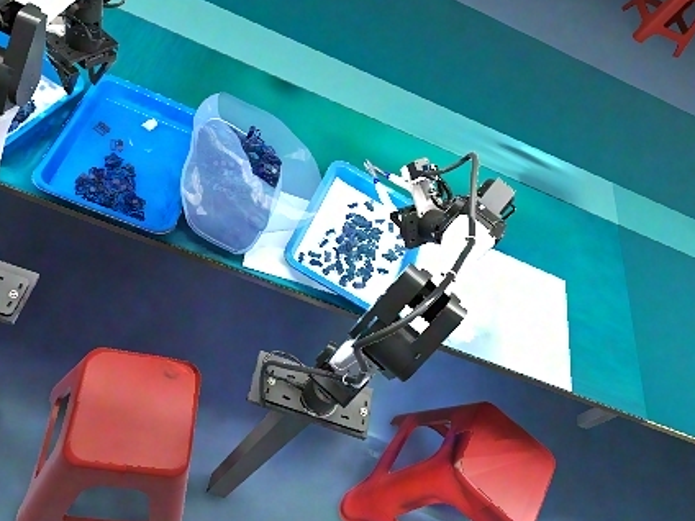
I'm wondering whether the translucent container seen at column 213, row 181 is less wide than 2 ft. Yes
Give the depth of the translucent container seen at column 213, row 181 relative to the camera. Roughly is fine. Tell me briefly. Somewhere near 4 ft.
